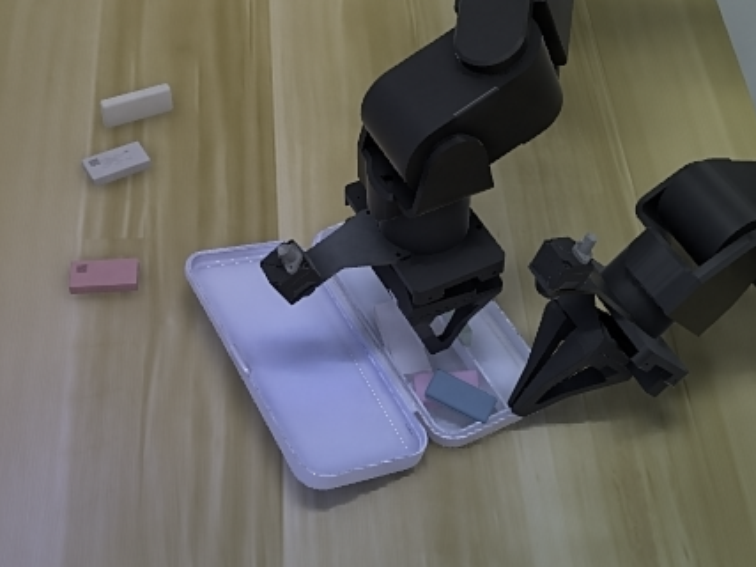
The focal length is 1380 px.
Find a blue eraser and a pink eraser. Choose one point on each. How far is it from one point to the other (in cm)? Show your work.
Blue eraser: at (450, 387), depth: about 89.0 cm
Pink eraser: at (115, 273), depth: about 94.7 cm
Difference across the image: about 24.6 cm
Depth difference = 94.7 - 89.0 = 5.7 cm
Distance = sqrt(difference across the image^2 + depth difference^2) = sqrt(24.6^2 + 5.7^2) = 25.3 cm
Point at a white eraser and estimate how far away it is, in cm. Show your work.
Position in the image: (105, 169)
Opposite edges: (86, 173), (146, 153)
Apparent size = sqrt((146 - 86)^2 + (173 - 153)^2) = 63 px
Physical size: about 4.5 cm
Distance from the camera = focal length * physical size / apparent size = 1380 * 4.5 / 63 = 98.6 cm
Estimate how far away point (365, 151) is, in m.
0.84
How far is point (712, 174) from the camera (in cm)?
86.3
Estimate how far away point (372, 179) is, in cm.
82.4
